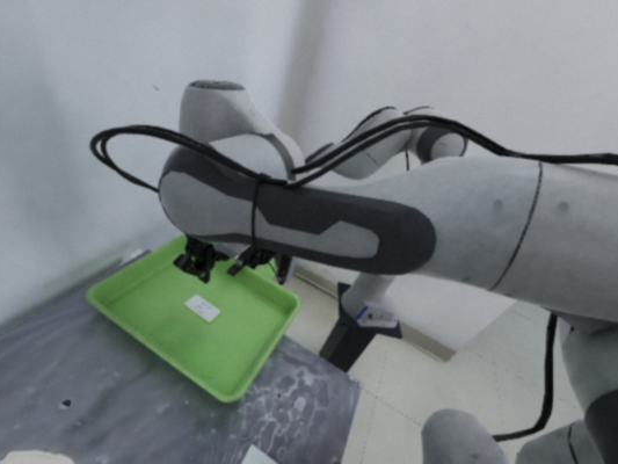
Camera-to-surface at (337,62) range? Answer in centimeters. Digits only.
109.5
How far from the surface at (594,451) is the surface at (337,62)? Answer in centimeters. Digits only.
121.8
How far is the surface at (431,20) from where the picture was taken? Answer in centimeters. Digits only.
93.4
